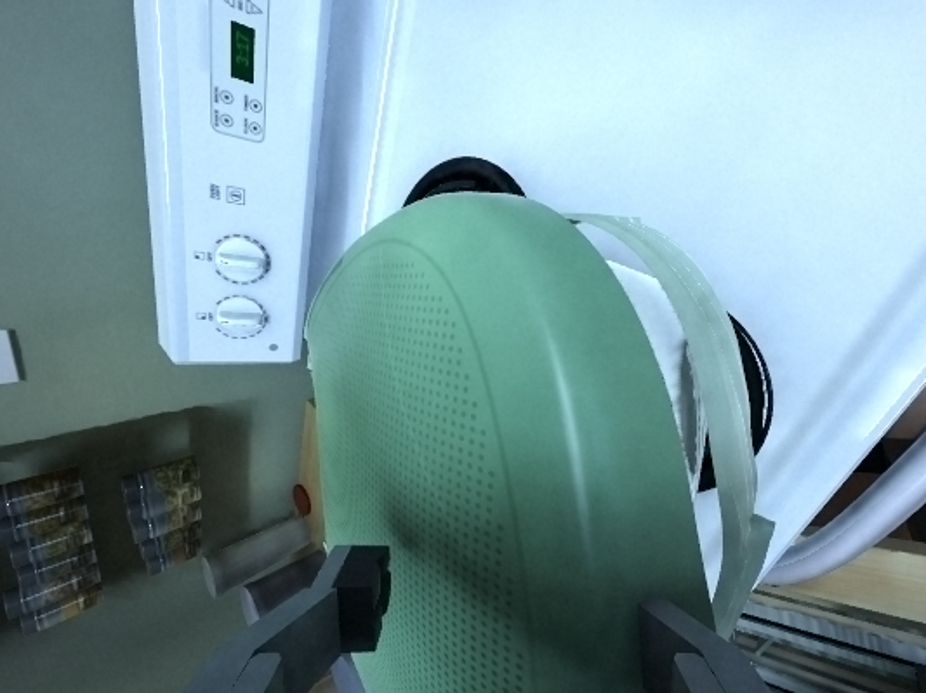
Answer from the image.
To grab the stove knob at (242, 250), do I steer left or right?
left
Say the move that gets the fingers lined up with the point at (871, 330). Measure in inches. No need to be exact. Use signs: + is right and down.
[+10, -2]
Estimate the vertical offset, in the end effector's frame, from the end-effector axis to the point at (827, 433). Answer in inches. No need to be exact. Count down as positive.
+1
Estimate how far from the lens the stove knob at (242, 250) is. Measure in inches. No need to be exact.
17
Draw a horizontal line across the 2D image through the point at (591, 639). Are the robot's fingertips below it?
no
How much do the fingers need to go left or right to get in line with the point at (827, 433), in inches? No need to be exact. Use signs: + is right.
+9
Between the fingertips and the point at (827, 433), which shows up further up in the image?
the point at (827, 433)
